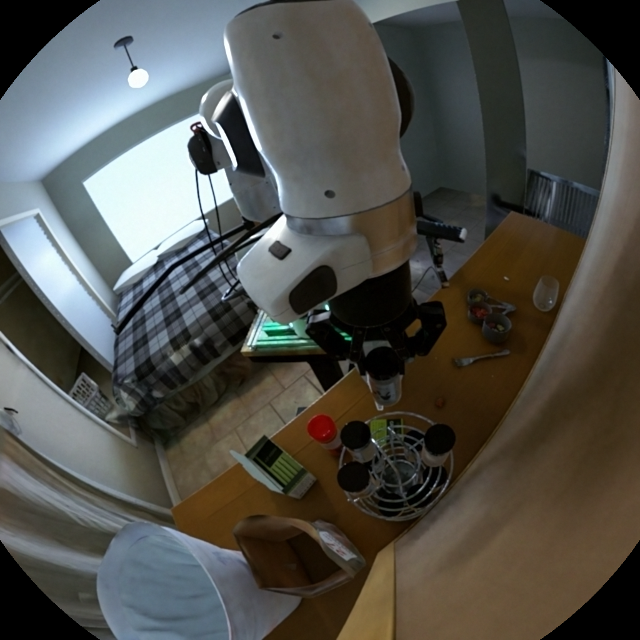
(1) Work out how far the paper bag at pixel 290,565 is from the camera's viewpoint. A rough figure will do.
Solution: Roughly 34 centimeters.
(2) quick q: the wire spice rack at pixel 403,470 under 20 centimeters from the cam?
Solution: No
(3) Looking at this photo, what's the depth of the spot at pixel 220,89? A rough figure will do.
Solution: The depth is 26 centimeters.
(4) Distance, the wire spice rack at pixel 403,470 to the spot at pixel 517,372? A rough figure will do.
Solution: About 38 centimeters apart.
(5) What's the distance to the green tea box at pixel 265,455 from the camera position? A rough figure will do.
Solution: About 54 centimeters from the camera.
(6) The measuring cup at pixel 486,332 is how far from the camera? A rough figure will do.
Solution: Around 62 centimeters.
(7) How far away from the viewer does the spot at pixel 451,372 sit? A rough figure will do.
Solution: The spot at pixel 451,372 sits about 61 centimeters away.
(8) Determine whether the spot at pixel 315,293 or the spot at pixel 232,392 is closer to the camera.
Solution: That's the spot at pixel 315,293.
